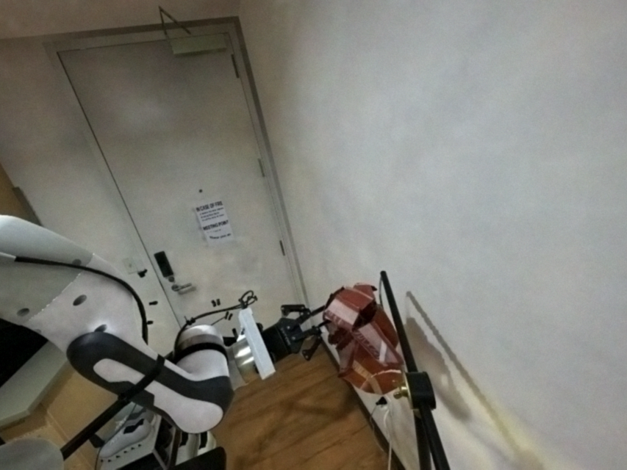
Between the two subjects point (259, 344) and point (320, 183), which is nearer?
point (259, 344)

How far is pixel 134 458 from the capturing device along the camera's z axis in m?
1.155

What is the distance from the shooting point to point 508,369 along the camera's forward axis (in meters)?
0.492

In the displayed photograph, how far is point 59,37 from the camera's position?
1.115 m

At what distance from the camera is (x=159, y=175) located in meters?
1.426

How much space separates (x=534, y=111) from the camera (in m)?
0.336

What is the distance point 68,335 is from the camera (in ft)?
0.855

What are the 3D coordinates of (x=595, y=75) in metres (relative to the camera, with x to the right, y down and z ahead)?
(0.297, -0.171, 0.283)

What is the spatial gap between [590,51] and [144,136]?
69.20 inches

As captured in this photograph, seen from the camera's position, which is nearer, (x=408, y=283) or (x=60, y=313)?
(x=60, y=313)

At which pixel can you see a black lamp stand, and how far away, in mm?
(420, 402), 333 mm

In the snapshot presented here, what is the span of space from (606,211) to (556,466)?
18.81 inches

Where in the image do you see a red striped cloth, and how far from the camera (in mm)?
[355, 330], 501 mm

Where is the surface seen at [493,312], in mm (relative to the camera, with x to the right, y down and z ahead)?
(334, 147, 481)

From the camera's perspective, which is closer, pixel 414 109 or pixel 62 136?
pixel 414 109

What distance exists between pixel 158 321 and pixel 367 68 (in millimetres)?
1953

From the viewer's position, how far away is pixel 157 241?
1.507 m

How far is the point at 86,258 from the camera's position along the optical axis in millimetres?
288

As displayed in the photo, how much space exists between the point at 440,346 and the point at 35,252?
0.811m
